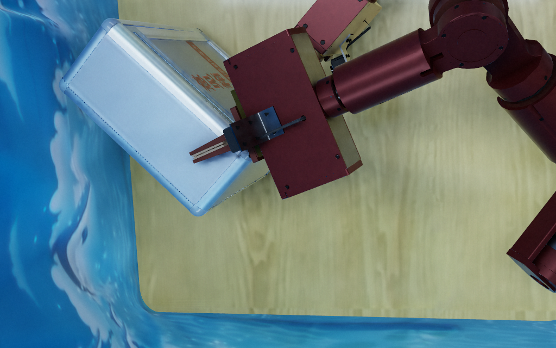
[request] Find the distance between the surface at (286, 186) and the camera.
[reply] 0.700 meters or so.
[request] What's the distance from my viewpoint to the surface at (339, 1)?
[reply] Close to 0.780 meters.
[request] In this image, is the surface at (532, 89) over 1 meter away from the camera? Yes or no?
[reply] No.
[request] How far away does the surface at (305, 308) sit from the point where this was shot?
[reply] Roughly 1.066 meters from the viewpoint.
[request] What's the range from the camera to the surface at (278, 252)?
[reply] That's 1.062 meters.
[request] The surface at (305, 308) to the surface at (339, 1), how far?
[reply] It comes to 0.469 meters.
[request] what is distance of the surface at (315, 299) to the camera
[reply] Approximately 1.061 meters.
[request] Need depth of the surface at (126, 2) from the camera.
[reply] Maybe 1.057 meters.
